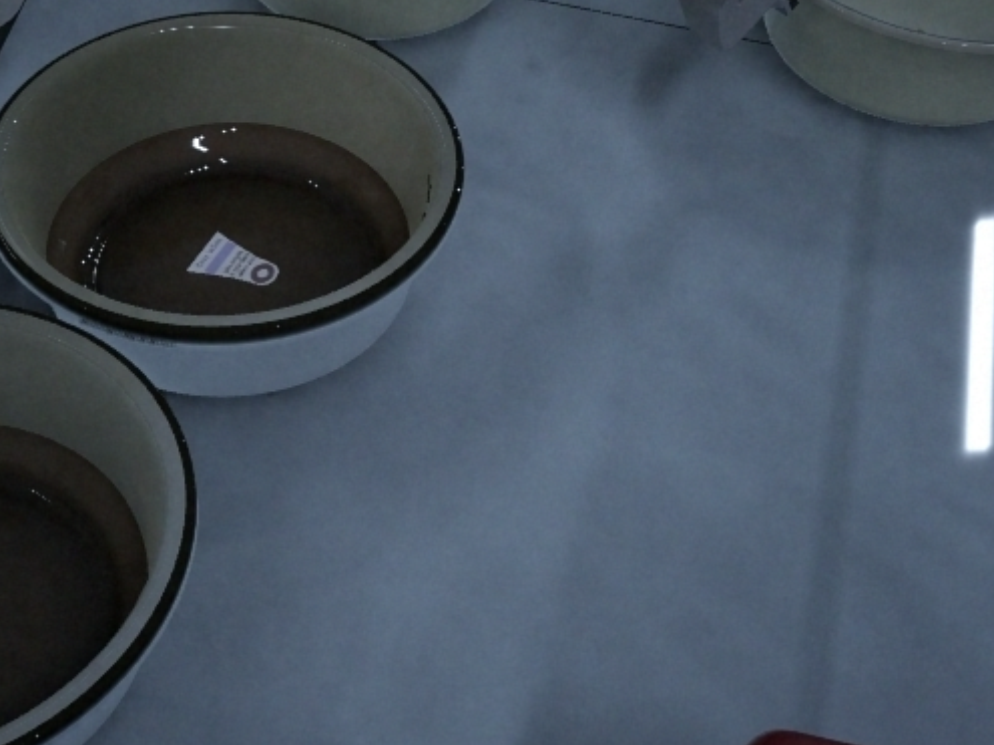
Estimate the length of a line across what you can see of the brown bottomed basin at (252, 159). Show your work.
True span ≈ 33.7 cm
Edge pixels: (51, 62), (399, 309)
Span in pixels = √((399 - 51)² + (309 - 62)²) = 427 px
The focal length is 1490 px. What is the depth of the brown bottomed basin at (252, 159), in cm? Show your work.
Distance from the camera = focal length × true span / span in pixels = 1490 × 33.7 / 427 = 117.6 cm
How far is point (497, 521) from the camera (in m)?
1.027
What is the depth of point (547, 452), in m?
1.068
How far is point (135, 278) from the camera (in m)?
1.165
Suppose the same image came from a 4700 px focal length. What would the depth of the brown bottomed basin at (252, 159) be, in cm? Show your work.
Distance from the camera = focal length × true span / span in pixels = 4700 × 33.7 / 427 = 370.9 cm
